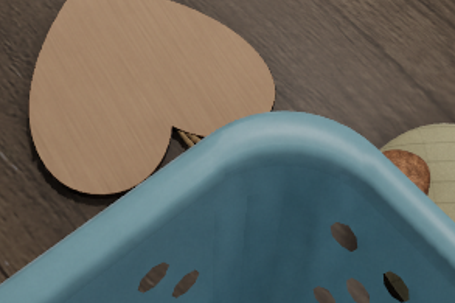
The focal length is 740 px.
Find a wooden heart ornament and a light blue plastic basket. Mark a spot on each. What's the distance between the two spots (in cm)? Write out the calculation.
Wooden heart ornament: at (121, 42), depth: about 23.9 cm
Light blue plastic basket: at (252, 300), depth: about 17.7 cm
Difference across the image: about 8.4 cm
Depth difference = 23.9 - 17.7 = 6.2 cm
Distance = sqrt(difference across the image^2 + depth difference^2) = sqrt(8.4^2 + 6.2^2) = 10.4 cm
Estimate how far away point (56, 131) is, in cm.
21.9
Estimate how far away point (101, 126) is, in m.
0.223
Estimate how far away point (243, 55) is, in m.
0.245
